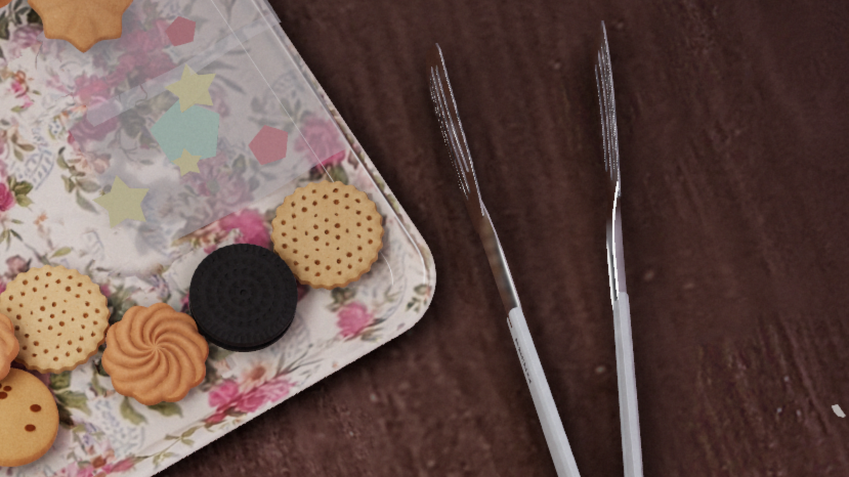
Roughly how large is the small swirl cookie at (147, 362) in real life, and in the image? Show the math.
Real size ≈ 4.5 cm
Opposite edges: (117, 392), (192, 318)
Size in the image = √((192 − 117)² + (392 − 318)²) = 105 px
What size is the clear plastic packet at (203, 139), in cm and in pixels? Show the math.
Real size ≈ 10.0 cm
Opposite edges: (102, 188), (315, 86)
Size in the image = √((315 − 102)² + (188 − 86)²) = 236 px
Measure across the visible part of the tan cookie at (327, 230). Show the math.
Real size ≈ 4.6 cm
Opposite edges: (295, 190), (362, 274)
Size in the image = √((362 − 295)² + (274 − 190)²) = 107 px
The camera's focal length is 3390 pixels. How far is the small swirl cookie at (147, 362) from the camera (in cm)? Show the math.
Depth = focal length × real size / size in the image = 3390 × 4.5 / 105 = 145.3 cm
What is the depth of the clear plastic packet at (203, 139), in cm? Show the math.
Depth = focal length × real size / size in the image = 3390 × 10.0 / 236 = 143.6 cm
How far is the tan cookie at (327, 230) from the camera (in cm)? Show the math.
Depth = focal length × real size / size in the image = 3390 × 4.6 / 107 = 145.7 cm
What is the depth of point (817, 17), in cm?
148.2
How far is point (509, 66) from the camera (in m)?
1.464
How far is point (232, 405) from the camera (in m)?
1.396
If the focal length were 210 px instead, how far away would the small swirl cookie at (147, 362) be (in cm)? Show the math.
Depth = focal length × real size / size in the image = 210 × 4.5 / 105 = 9.0 cm
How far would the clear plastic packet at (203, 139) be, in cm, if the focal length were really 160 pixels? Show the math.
Depth = focal length × real size / size in the image = 160 × 10.0 / 236 = 6.8 cm
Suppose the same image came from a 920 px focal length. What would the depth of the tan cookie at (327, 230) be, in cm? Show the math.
Depth = focal length × real size / size in the image = 920 × 4.6 / 107 = 39.6 cm
